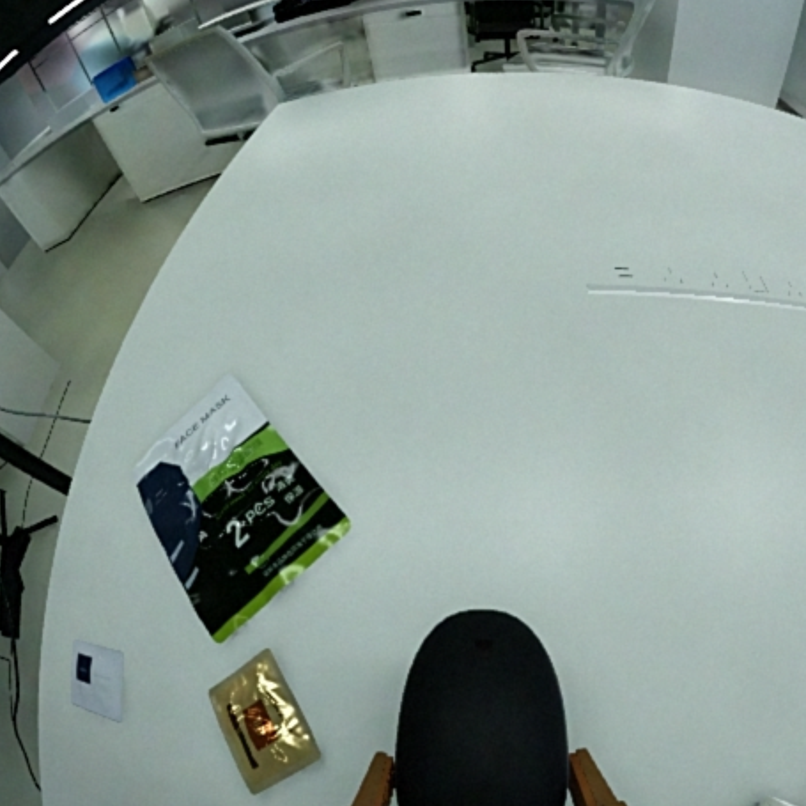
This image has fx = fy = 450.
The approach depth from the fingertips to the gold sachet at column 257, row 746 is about 0.064 m.
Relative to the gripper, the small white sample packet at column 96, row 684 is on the left.
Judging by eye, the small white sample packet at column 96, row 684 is 0.214 m from the camera.
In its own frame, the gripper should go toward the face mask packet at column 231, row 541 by 0.151 m left and 0.060 m up.
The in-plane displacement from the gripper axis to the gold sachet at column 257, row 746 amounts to 0.121 m left and 0.050 m down.
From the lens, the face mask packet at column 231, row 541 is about 0.251 m away.
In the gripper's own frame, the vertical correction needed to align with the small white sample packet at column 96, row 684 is 0.050 m down.
